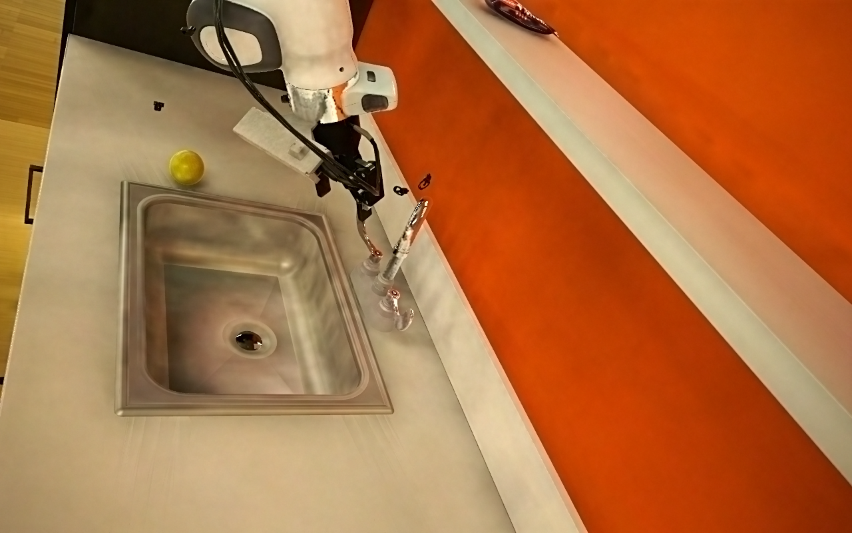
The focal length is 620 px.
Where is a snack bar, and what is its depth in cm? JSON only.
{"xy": [527, 20], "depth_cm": 81.2}
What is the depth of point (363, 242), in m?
1.208
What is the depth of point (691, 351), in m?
0.656
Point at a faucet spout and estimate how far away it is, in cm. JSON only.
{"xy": [414, 227], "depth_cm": 89.4}
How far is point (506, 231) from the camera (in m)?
0.952
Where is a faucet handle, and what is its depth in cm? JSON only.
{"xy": [401, 323], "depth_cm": 94.3}
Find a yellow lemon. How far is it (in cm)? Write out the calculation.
Location: (188, 164)
Edges: (187, 150), (187, 185)
Apparent size = 185 − 150 = 35 px
Physical size ≈ 6.1 cm
Distance = focal length × physical size / apparent size = 620 × 6.1 / 35 = 108.1 cm
